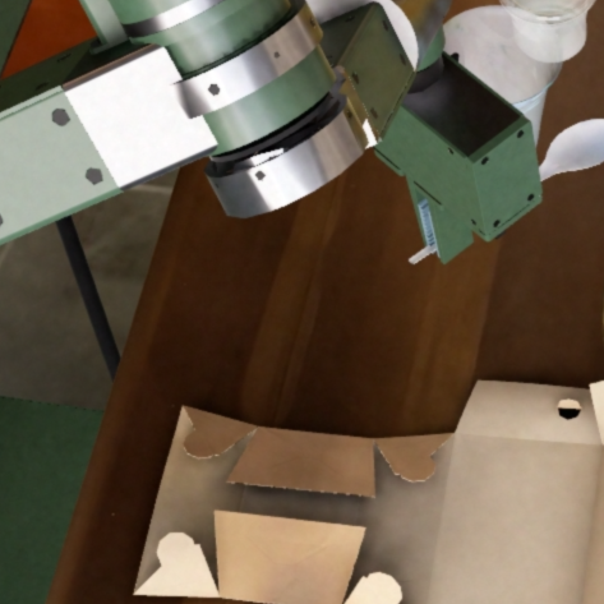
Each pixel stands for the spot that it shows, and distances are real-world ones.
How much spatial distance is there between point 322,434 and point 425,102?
28.7 centimetres

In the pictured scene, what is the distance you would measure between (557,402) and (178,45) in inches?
26.56

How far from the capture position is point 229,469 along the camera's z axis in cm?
148.9

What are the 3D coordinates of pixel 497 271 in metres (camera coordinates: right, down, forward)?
(0.131, -0.021, 1.574)

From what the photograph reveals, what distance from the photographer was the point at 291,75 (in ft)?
2.889

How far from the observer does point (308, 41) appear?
88.4 cm

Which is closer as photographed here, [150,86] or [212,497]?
[150,86]

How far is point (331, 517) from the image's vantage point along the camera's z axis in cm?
146.3

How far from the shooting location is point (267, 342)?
1552 millimetres

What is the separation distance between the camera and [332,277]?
62.27 inches

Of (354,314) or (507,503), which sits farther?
(354,314)

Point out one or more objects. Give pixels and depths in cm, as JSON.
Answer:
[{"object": "white plastic spoon", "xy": [599, 133], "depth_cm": 148.2}, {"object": "flattened cardboard box", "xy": [399, 534], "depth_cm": 145.2}]

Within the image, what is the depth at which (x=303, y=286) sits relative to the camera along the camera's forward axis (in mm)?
1579

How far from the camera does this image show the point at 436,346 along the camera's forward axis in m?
1.540

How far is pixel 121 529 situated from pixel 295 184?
62.3 cm

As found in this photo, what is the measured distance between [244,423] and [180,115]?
0.642m

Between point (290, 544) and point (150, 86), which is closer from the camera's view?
point (150, 86)

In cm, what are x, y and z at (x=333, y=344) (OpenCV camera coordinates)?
(2.1, 2.8, 154.7)
